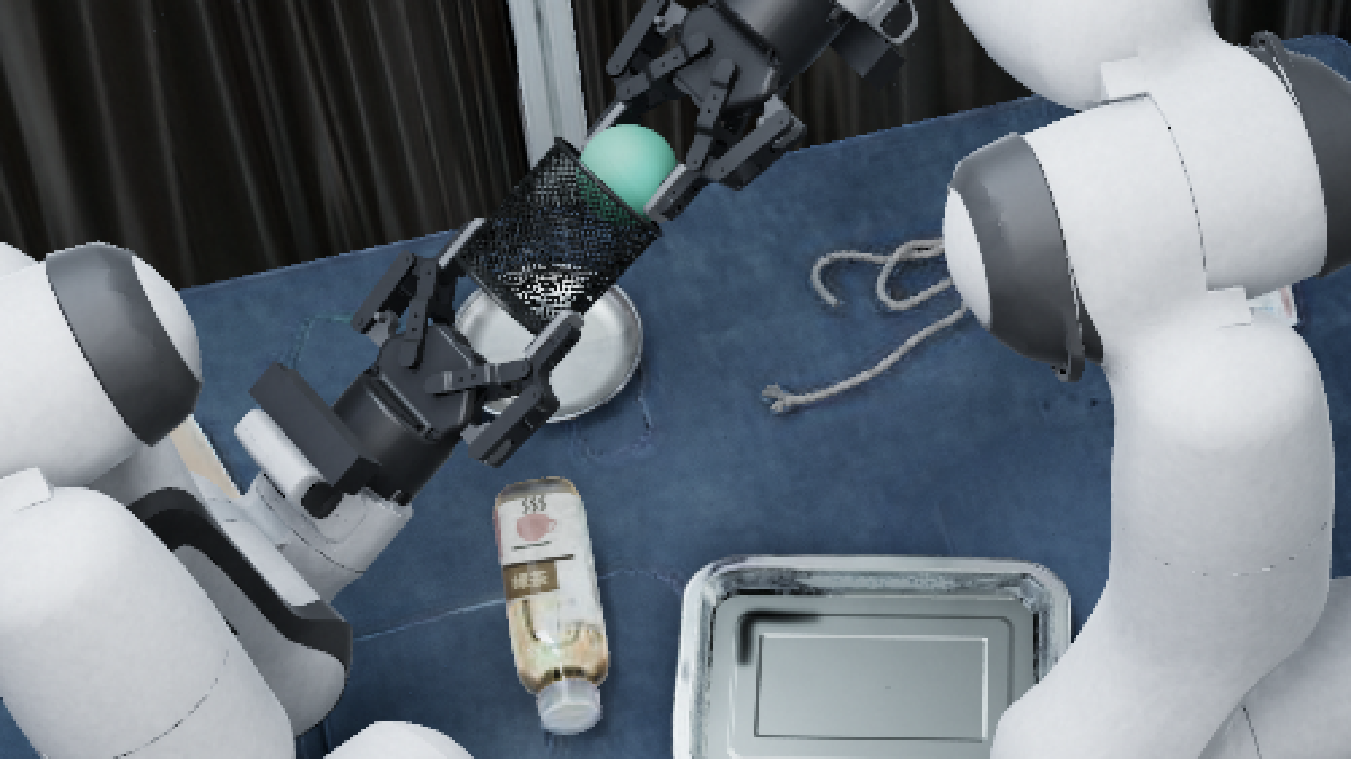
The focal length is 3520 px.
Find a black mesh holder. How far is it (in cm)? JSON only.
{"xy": [625, 259], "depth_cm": 212.1}
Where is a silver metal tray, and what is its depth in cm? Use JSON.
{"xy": [819, 717], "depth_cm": 229.4}
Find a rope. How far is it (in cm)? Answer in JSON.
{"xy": [910, 254], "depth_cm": 249.3}
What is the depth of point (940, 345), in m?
2.46
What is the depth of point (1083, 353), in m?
1.67
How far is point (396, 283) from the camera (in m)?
2.16
